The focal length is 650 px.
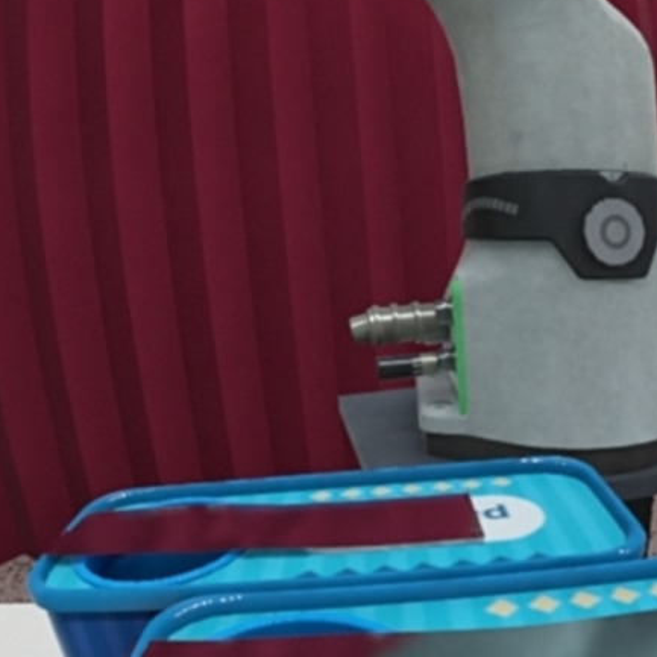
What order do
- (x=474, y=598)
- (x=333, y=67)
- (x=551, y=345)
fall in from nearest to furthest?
1. (x=474, y=598)
2. (x=551, y=345)
3. (x=333, y=67)

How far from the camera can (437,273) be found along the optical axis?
172.6 centimetres

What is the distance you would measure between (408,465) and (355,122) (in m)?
1.42

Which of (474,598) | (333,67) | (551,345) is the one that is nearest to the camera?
(474,598)

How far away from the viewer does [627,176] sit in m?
0.30

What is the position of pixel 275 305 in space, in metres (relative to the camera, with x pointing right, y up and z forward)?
(-0.139, 0.061, 1.717)

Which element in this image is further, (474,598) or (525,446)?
(525,446)

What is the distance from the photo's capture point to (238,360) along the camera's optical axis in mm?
1738

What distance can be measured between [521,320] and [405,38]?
155.4 centimetres

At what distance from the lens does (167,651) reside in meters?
0.06

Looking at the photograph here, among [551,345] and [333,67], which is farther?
[333,67]

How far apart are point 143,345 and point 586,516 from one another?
1.68 meters

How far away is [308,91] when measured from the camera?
1691 mm

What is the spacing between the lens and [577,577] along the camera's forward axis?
0.06 metres

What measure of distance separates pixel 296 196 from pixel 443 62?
537 millimetres

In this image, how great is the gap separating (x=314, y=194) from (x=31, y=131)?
2.556 feet

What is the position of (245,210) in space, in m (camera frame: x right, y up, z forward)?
(-0.223, 0.321, 1.723)

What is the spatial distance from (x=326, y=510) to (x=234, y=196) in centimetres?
168.0

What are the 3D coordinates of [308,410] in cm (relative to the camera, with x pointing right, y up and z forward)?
(-5.3, -22.0, 173.8)

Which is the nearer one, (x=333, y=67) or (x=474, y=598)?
(x=474, y=598)

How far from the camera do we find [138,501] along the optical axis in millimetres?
103

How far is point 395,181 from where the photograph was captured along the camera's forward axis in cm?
174.6

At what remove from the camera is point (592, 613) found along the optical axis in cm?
5.9
